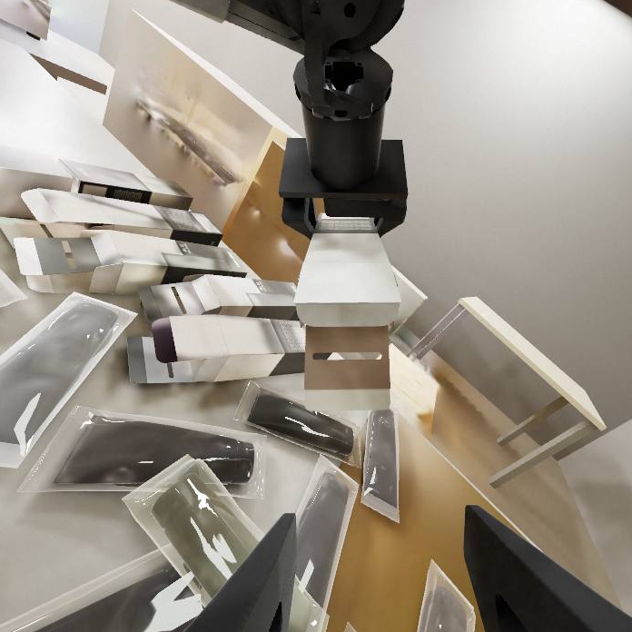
Estimate the left/right move needed to align the gripper with the spot at (344, 380). [mm]
11 left
What forward advance puts the fingertips level with the open box at (230, 350)? [mm]
241
whats the distance gripper tips -> the spot at (367, 232)
[mm]
234
Does the open box at (230, 350) appear on the right-hand side relative to the gripper? Yes or no?
no
If the hand keeps moving straight where it points, how far until the fingertips are level with the spot at (344, 380)? [mm]
127
